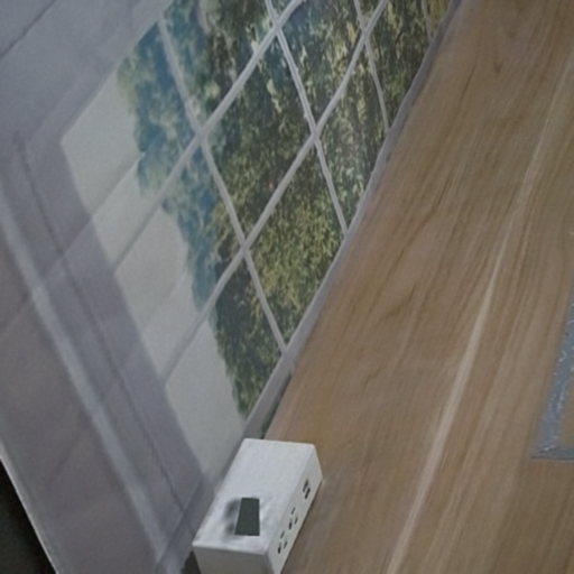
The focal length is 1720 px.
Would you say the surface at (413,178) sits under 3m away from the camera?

yes

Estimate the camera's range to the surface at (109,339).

1.46m

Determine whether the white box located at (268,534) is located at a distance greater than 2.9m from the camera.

no

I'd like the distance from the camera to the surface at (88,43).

1.43m

